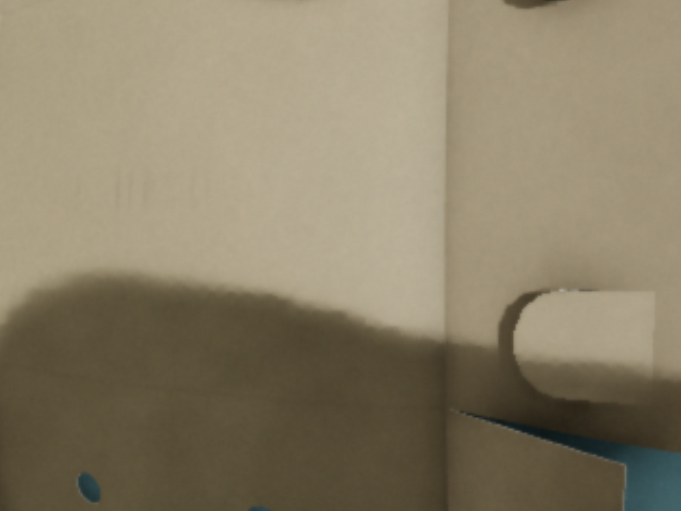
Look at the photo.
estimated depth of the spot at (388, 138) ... 129 mm.
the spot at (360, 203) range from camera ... 131 mm.
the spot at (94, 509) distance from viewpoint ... 156 mm.
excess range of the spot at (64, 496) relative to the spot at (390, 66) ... 31 mm.
